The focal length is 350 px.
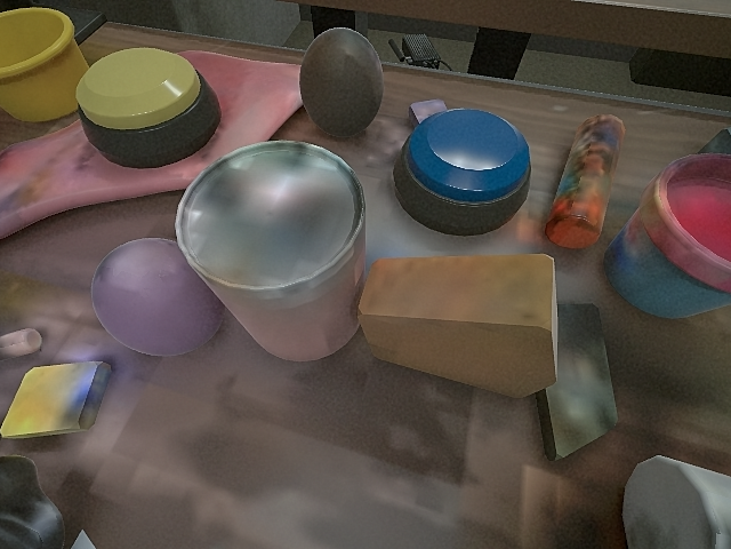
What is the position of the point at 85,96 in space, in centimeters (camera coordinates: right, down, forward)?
(-15.7, -9.9, 18.9)

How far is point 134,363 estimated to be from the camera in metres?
0.173

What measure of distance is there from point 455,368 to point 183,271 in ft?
0.399

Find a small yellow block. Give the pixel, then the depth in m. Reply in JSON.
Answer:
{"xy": [41, 398], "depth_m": 0.154}

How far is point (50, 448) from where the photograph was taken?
15.4cm

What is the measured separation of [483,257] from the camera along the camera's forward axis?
120mm

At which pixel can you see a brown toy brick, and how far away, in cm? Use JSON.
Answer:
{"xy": [487, 316], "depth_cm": 10.8}

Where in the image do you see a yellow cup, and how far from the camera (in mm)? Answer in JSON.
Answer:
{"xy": [31, 64], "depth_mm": 225}

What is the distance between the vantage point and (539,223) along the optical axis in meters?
0.216

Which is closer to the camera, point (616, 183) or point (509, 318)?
point (509, 318)

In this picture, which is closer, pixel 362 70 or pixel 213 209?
pixel 213 209

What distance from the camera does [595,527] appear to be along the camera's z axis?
144 millimetres

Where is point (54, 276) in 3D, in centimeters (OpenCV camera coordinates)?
(-18.2, 0.1, 19.7)

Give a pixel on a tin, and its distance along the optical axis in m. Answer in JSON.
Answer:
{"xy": [295, 239], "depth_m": 0.114}

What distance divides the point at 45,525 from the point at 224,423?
6.6cm

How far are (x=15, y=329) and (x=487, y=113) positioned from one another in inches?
11.36

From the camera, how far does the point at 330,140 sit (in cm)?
25.1

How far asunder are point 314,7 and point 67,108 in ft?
3.396

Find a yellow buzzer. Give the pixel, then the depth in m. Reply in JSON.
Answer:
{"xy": [145, 120], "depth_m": 0.191}

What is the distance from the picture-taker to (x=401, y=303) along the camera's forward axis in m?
0.124

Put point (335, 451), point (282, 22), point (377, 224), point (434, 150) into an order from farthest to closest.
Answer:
point (282, 22), point (377, 224), point (434, 150), point (335, 451)

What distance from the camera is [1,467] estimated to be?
0.421 ft

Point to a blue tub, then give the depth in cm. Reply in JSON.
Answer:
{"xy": [688, 225], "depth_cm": 15.9}
